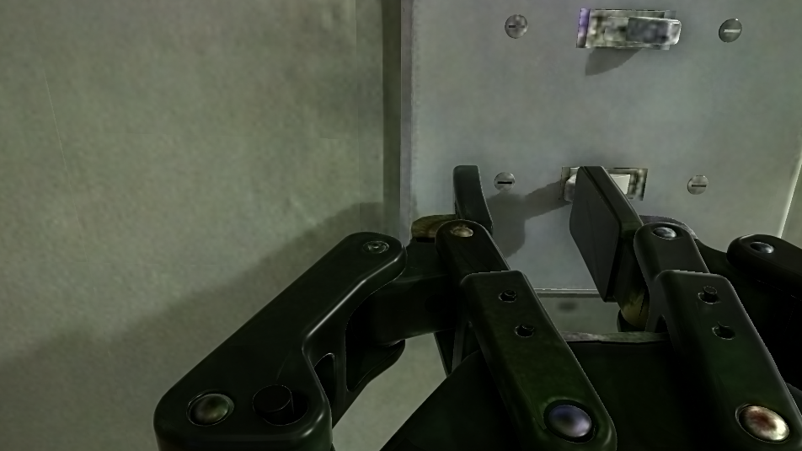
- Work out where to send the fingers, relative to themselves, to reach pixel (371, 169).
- Roughly 45 millimetres to the left, 1 millimetre up and 17 millimetres forward.
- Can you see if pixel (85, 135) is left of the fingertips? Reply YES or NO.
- YES
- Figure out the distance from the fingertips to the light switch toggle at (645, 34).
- About 54 millimetres from the light switch toggle at (645, 34).
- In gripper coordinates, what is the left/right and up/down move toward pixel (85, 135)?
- To center pixel (85, 135) on the tool axis, the gripper moves 132 millimetres to the left and 13 millimetres up.
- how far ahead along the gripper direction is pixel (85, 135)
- 17 millimetres more.
